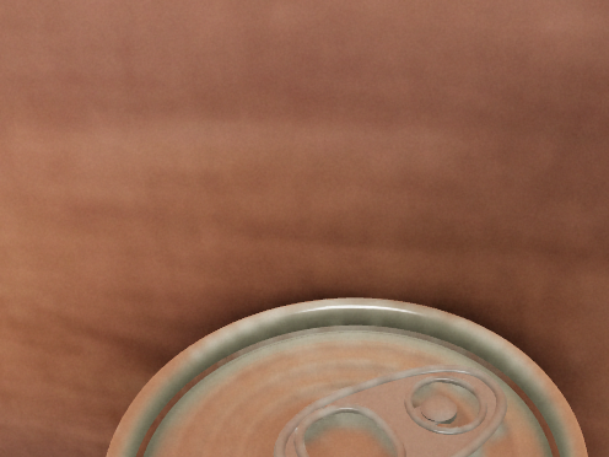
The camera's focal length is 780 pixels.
Operator: Estimate the distance from the camera to the point at [571, 316].
[A] 102 millimeters [B] 49 millimeters [C] 210 millimeters
Robot: A
Operator: What is the depth value of the point at [205, 164]?
[A] 172 millimeters [B] 107 millimeters
Robot: B
Operator: Tell me the distance from the viewpoint to the point at [14, 28].
[A] 76 millimeters [B] 106 millimeters
Robot: B
Operator: Please report the distance between the lens and the point at [317, 413].
[A] 133 millimeters [B] 65 millimeters [C] 93 millimeters
Robot: C
